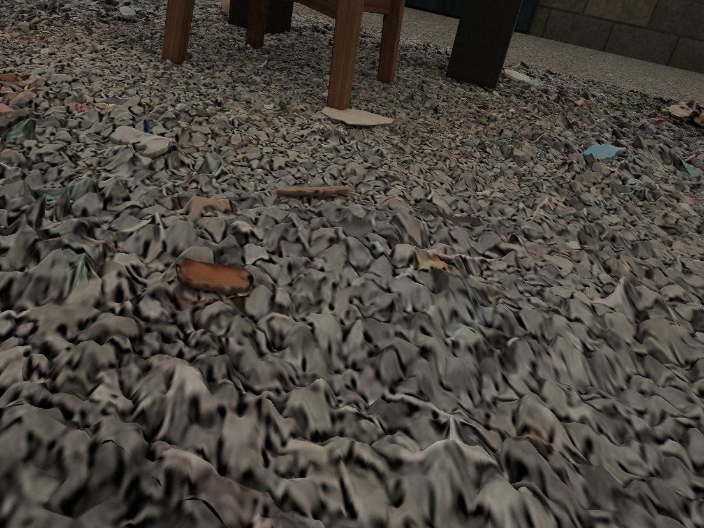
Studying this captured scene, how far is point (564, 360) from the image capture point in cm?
48.0

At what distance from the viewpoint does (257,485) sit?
0.32 m

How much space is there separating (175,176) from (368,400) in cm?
37.9

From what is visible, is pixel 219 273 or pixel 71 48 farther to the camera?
pixel 71 48

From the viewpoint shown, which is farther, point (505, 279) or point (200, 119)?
point (200, 119)

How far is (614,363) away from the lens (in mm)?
491

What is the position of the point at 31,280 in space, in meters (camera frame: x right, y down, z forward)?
(-0.235, 0.012, 0.414)

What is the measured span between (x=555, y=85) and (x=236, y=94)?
1.21m

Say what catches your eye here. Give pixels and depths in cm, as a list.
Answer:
- small brown stick (294,192): 66.0 cm
- flat pale beige slab (331,112): 99.5 cm
- round brown wooden table (347,30): 97.9 cm
- whitish irregular fragment (155,148): 67.8 cm
- orange brown cylinder (187,274): 44.6 cm

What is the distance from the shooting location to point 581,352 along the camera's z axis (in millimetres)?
492

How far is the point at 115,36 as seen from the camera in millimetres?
1209

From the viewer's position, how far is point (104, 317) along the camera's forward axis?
0.40 metres

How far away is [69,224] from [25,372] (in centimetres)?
16.6

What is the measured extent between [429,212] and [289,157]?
22.0cm

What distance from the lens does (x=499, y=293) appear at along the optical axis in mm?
540

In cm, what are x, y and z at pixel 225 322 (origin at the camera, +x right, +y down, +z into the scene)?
(-9.4, 4.3, 42.1)

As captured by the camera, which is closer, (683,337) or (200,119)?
(683,337)

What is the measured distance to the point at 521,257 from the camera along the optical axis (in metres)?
0.63
